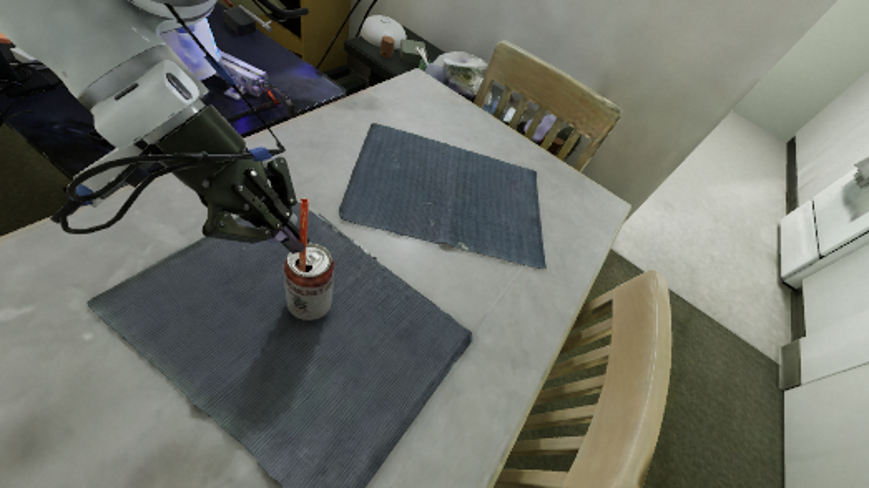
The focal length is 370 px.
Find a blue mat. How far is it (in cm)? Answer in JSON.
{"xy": [230, 322], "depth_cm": 54.1}
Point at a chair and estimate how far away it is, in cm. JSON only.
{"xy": [643, 334], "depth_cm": 62.2}
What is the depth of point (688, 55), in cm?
142.9
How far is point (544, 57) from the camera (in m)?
1.722
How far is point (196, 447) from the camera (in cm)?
44.8
